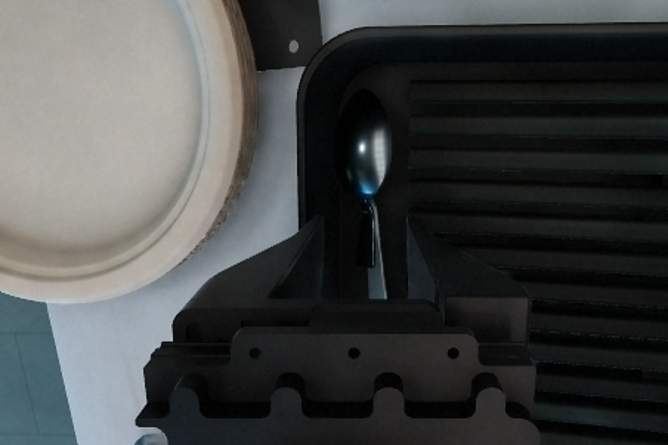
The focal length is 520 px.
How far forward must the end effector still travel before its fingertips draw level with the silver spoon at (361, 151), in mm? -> About 32 mm.
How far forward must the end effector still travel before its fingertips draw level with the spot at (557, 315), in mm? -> About 19 mm.
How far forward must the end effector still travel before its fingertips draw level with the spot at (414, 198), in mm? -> About 33 mm.
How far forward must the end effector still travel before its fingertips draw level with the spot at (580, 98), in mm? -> About 23 mm.
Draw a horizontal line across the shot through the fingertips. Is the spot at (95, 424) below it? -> Yes.
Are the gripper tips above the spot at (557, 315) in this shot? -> Yes.
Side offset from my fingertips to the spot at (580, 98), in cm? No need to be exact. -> 9 cm to the right, roughly.
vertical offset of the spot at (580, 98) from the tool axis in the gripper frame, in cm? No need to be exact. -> It's 5 cm up.
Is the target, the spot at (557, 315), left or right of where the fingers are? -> Right, I think.
